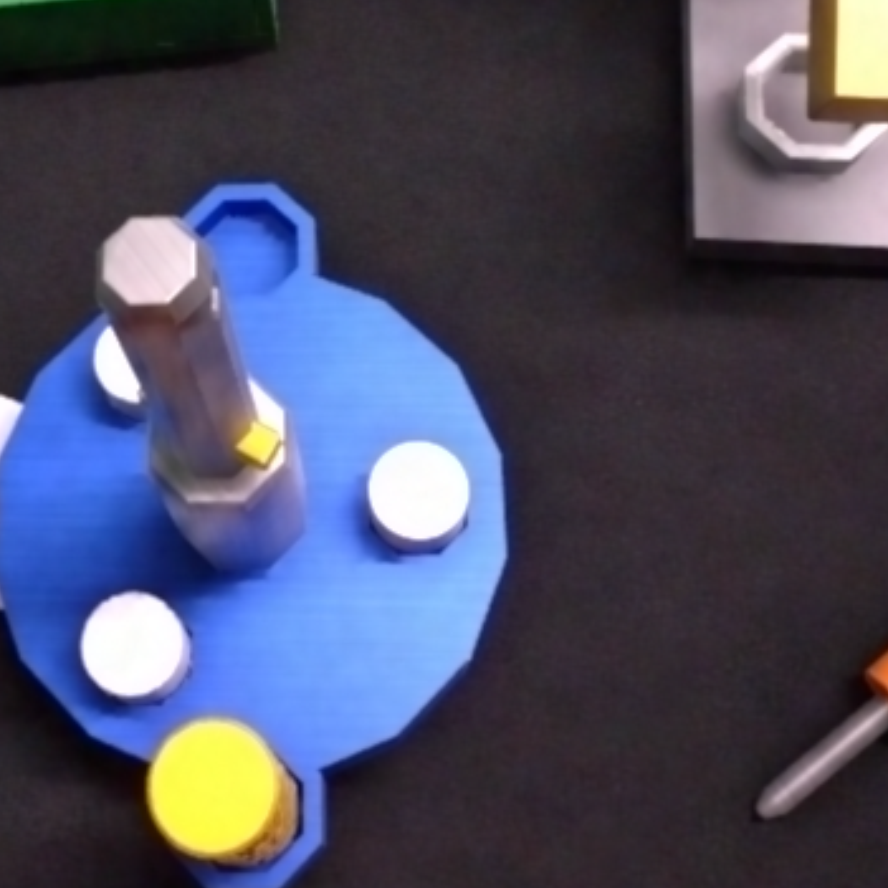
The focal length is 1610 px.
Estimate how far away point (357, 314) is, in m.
0.32
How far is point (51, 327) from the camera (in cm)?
35.1
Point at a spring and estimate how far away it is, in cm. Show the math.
Position in the image: (201, 813)
Edge pixels: (168, 839), (273, 756)
Apparent span = sqrt((273 - 168)^2 + (839 - 756)^2) = 134 px
Actual span ≈ 2.0 cm
Distance = focal length * actual span / apparent span = 1610 * 2.0 / 134 = 24.0 cm
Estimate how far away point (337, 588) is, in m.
0.30
